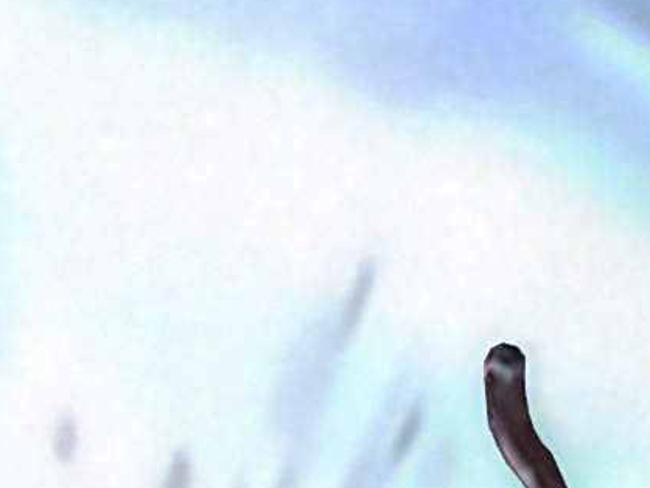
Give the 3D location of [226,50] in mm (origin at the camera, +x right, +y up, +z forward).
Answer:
(-17, 32, 101)

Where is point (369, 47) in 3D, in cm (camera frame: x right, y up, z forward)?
(0.7, 3.2, 10.0)

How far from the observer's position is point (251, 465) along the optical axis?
4.15 inches

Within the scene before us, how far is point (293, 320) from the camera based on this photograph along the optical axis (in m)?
0.10

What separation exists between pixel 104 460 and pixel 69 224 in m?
0.04

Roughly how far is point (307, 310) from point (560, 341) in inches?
1.68

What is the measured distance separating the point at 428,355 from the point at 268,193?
0.122ft

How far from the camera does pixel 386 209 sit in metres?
0.10

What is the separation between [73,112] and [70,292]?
0.03 m

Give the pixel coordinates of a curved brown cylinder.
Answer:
[524,460]

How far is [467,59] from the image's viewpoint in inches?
3.91

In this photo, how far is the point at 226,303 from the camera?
104mm

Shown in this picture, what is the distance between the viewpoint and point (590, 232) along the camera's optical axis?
3.90 inches

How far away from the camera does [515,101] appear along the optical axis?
99 mm

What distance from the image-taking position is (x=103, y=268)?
0.343ft
